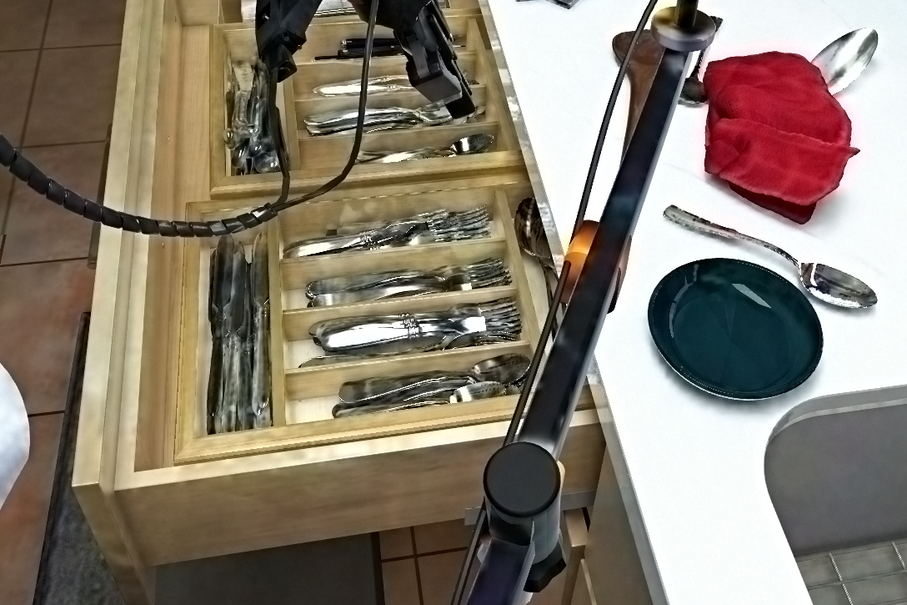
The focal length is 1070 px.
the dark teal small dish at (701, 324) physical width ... 12.8cm.
